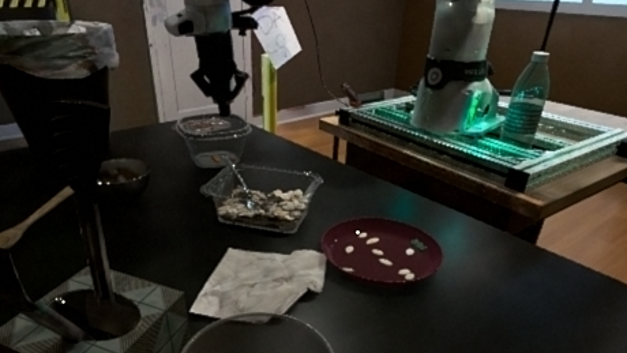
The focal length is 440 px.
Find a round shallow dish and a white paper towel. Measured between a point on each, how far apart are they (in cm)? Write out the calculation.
Round shallow dish: at (335, 244), depth: about 71.7 cm
White paper towel: at (250, 284), depth: about 61.1 cm
Offset in the image plane: about 14.1 cm
Depth offset = 71.7 - 61.1 = 10.6 cm
Straight-line distance = sqrt(offset in the image plane^2 + depth offset^2) = sqrt(14.1^2 + 10.6^2) = 17.6 cm
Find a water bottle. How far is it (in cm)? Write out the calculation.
Location: (530, 113)
Edges: (512, 94), (544, 103)
Size in pixels = sqrt((544 - 512)^2 + (103 - 94)^2) = 33 px
Physical size: about 6.3 cm
Distance = focal length * physical size / size in pixels = 440 * 6.3 / 33 = 84.0 cm
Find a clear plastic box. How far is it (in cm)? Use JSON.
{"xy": [226, 179], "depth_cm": 79.9}
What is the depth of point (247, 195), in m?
0.795
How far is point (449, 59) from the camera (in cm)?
85.9
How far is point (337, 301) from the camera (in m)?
0.594
